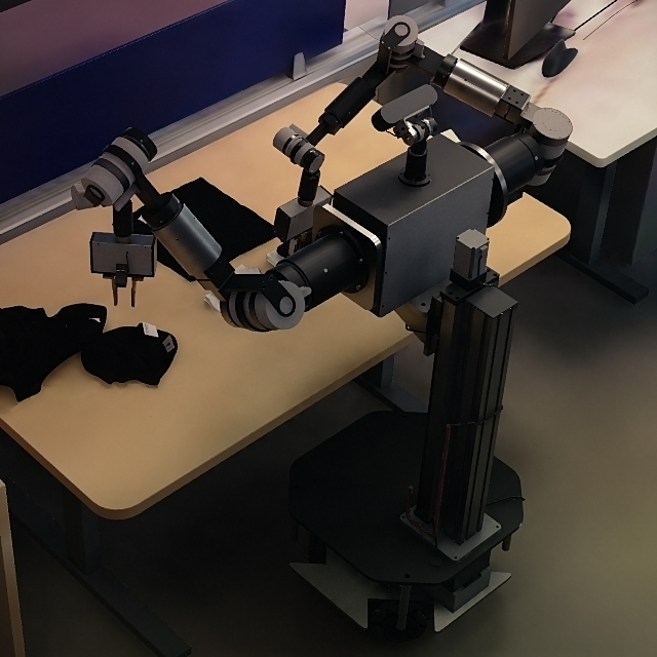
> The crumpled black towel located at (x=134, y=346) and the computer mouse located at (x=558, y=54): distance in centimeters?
Approximately 165 cm.
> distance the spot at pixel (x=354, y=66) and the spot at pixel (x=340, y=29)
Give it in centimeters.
Approximately 13 cm.
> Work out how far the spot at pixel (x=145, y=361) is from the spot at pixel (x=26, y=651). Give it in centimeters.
Approximately 85 cm.
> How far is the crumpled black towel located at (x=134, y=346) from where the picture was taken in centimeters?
Approximately 379 cm.
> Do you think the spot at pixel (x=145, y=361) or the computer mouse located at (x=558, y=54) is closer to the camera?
The spot at pixel (x=145, y=361).
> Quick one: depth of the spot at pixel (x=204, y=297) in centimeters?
Approximately 395 cm.
